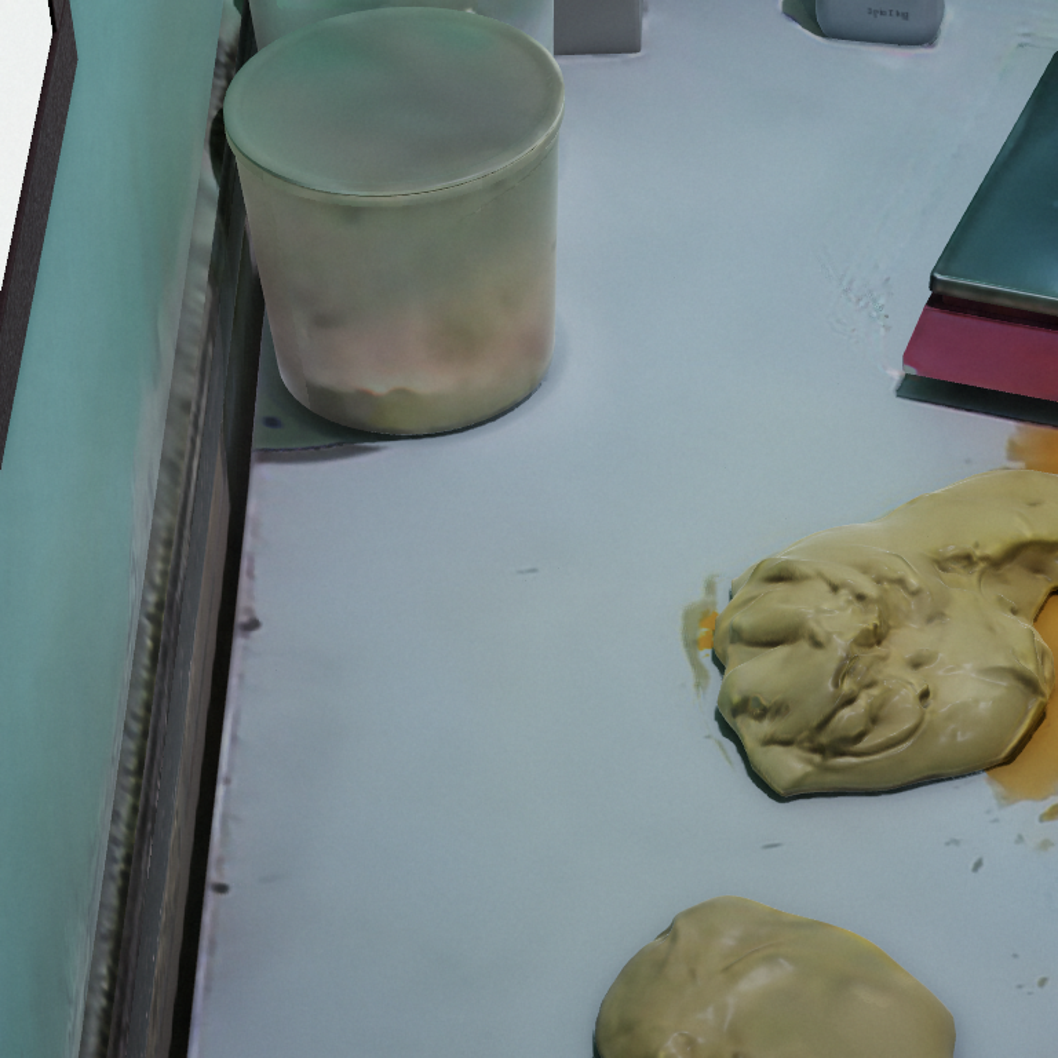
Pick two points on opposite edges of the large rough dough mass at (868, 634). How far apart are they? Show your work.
True size ≈ 22.4 cm
Edges: (713, 645), (1033, 624)
Size in the image = √((1033 - 713)² + (645 - 624)²) = 321 px
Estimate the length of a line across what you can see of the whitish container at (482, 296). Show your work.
True size ≈ 22.4 cm
Edges: (262, 284), (556, 262)
Size in the image = √((556 - 262)² + (284 - 262)²) = 295 px
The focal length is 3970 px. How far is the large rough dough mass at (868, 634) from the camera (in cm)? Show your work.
Depth = focal length × true size / size in the image = 3970 × 22.4 / 321 = 277.0 cm
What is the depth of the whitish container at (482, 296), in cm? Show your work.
Depth = focal length × true size / size in the image = 3970 × 22.4 / 295 = 301.5 cm
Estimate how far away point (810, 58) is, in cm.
344.0
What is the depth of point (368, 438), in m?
3.046
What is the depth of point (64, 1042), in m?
2.201
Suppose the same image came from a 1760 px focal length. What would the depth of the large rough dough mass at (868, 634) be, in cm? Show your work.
Depth = focal length × true size / size in the image = 1760 × 22.4 / 321 = 122.8 cm
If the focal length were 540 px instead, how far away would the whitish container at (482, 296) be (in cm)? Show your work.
Depth = focal length × true size / size in the image = 540 × 22.4 / 295 = 41.0 cm
